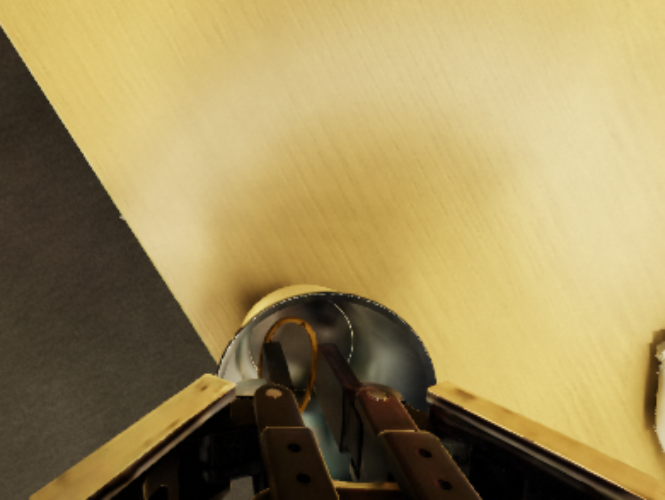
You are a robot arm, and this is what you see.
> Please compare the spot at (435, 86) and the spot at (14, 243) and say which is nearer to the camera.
the spot at (435, 86)
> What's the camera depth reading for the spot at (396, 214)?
around 20.5 centimetres
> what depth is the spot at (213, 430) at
around 10.2 centimetres
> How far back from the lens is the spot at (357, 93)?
around 19.0 centimetres
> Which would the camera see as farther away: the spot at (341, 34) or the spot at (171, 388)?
the spot at (171, 388)
